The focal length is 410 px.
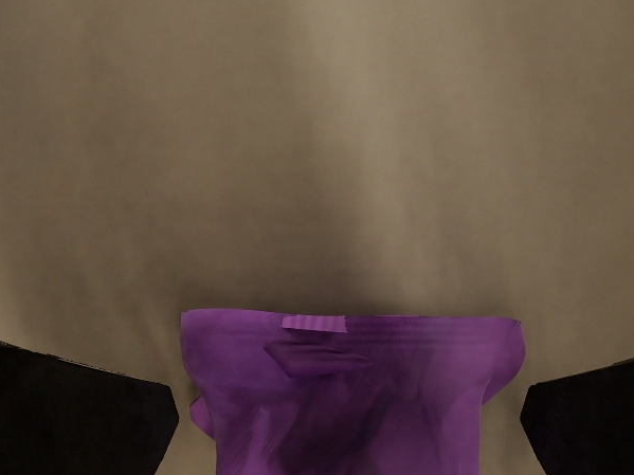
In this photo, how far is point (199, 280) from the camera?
94 millimetres

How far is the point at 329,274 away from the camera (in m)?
0.09

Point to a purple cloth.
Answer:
(402, 418)

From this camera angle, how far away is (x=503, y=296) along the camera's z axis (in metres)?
0.09

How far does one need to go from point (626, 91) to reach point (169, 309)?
5.06 inches

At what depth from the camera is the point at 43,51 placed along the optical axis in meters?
0.09

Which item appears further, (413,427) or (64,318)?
(64,318)

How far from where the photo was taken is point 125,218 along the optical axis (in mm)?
94

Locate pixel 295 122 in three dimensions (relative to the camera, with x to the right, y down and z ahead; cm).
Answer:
(-0.5, -2.5, 8.7)

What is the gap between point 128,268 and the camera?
9.6cm

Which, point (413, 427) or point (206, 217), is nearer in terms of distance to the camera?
point (413, 427)

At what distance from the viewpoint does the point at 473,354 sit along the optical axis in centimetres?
6.9

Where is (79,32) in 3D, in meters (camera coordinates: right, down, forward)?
(-0.065, -0.053, 0.087)

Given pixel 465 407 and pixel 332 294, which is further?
pixel 332 294

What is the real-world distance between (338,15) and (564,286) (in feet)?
0.28

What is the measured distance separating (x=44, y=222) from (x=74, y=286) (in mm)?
19

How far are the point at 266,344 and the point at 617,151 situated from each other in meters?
0.10

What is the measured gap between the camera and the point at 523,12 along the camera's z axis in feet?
0.26
